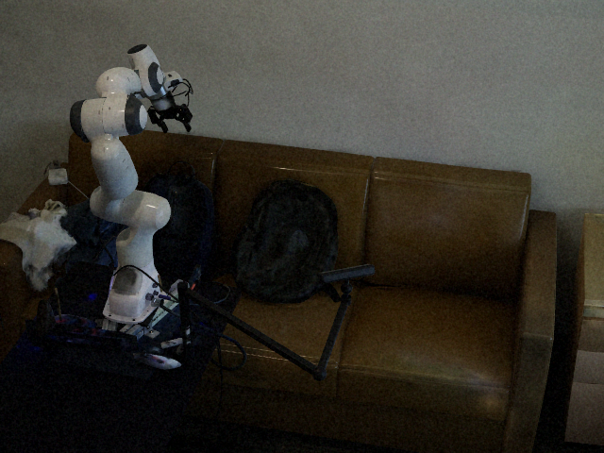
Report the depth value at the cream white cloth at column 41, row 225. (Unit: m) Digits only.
3.90
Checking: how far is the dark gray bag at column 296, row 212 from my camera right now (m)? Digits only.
3.99
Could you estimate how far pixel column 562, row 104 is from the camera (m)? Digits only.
3.79
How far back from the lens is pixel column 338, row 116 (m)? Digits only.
4.00
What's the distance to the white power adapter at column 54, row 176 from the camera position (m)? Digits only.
4.14
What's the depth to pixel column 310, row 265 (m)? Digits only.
3.94
